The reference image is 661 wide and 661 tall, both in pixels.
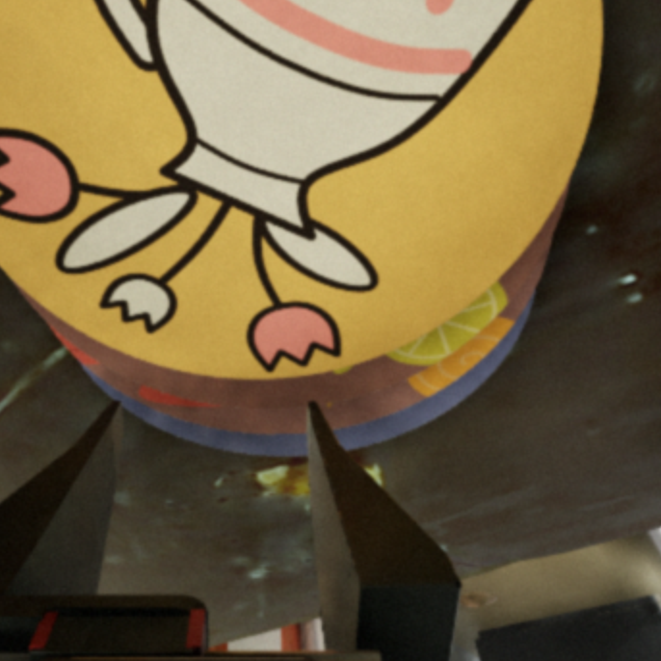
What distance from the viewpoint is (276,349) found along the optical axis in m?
0.171

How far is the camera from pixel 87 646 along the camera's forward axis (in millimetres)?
92

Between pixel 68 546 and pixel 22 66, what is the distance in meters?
0.116

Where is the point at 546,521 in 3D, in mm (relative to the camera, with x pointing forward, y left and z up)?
(297, -105, -96)

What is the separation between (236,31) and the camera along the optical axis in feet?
0.344

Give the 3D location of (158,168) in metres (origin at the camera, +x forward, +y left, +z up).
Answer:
(0.123, 0.044, 0.041)

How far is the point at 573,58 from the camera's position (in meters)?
0.119

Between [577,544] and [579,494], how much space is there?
0.055 meters

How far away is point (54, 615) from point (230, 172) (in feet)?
0.336

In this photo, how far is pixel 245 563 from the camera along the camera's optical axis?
0.312 m

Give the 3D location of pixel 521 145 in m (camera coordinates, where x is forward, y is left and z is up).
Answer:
(0.132, -0.043, 0.045)

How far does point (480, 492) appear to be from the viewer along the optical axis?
0.894 ft

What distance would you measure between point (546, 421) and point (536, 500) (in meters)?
0.065

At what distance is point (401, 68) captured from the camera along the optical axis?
115 mm

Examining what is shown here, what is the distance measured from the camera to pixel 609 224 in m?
0.169

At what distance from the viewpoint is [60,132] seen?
114 millimetres
